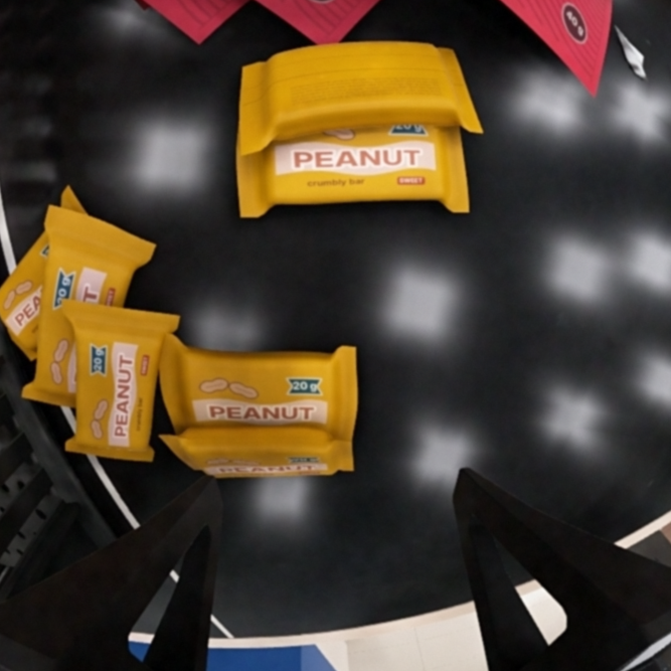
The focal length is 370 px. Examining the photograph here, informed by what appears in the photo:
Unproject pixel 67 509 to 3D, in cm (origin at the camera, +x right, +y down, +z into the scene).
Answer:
(-13.9, 8.6, 14.1)

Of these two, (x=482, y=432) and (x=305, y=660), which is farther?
(x=305, y=660)

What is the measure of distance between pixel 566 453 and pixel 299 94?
0.197 m

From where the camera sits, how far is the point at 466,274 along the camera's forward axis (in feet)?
0.427

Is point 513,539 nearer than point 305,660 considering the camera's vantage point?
Yes

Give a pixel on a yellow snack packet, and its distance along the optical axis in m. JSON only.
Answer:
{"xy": [317, 458], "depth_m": 0.126}

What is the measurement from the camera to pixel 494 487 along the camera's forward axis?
8.3cm

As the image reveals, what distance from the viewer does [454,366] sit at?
142mm

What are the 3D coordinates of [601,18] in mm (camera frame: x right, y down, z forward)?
(101, -127, 80)

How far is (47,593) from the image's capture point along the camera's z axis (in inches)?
1.44

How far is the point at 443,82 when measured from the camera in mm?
91

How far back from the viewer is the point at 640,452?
166mm

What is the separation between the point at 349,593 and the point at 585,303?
0.676 feet

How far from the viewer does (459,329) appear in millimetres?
137

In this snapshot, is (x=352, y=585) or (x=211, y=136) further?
(x=352, y=585)

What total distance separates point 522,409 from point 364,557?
0.115 m

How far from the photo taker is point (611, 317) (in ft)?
0.450
